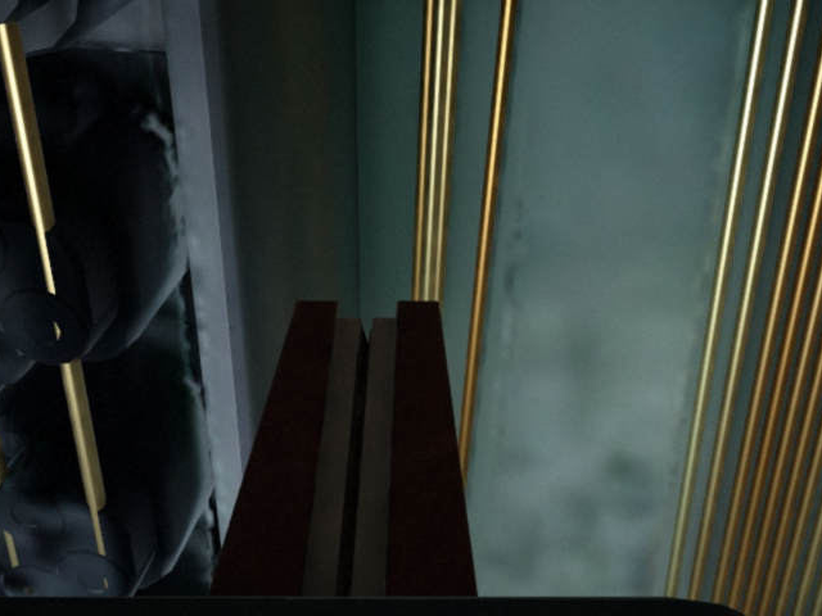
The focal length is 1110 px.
What is the forward (approach-axis) distance from the jaw tips to the spot at x=303, y=158 (centimetres)?
=> Roughly 6.3 centimetres
Distance from the end of the fingers to the spot at x=314, y=31, please. I need it in centimetres.
=> Roughly 7.2 centimetres
Looking at this frame, should the TCP go left to align with the spot at x=131, y=457?
=> Yes
How far is the spot at x=131, y=457 in front of your fingers, counting only the direction they point (centimetres)?
=> Roughly 4.2 centimetres
The spot at x=303, y=158 is on the left or the right of the end effector?
=> Left
